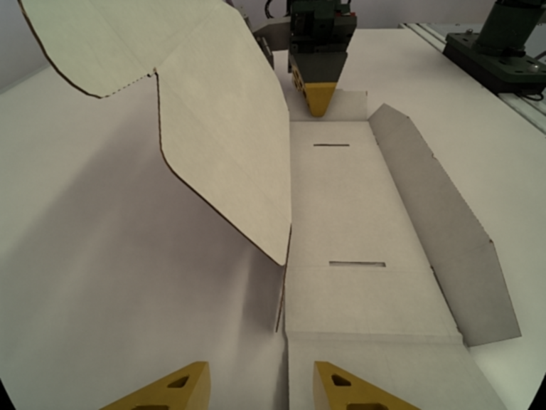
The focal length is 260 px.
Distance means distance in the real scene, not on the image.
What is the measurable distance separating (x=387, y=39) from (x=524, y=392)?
61.7 cm

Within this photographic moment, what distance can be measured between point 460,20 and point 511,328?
2.617 feet

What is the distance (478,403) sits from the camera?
11.4cm

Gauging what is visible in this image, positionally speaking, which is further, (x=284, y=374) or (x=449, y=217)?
(x=449, y=217)

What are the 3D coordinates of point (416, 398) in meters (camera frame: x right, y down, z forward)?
(0.065, 0.087, 0.116)

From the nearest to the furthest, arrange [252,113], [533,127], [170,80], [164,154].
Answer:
[164,154], [170,80], [252,113], [533,127]

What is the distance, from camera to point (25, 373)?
0.136 metres

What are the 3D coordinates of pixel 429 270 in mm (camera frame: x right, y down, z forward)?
(105, 43, 171)

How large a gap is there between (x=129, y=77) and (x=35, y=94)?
17.44 inches

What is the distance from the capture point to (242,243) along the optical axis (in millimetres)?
191

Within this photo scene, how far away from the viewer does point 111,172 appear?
0.816 feet

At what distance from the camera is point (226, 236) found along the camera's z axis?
0.195 meters

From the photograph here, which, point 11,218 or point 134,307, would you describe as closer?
point 134,307

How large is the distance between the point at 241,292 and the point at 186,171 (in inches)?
4.28

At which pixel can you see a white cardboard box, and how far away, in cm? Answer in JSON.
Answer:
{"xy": [264, 181], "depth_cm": 13.8}

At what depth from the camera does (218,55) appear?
0.143 metres

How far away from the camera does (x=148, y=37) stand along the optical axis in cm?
9.2

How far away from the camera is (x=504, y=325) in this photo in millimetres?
130
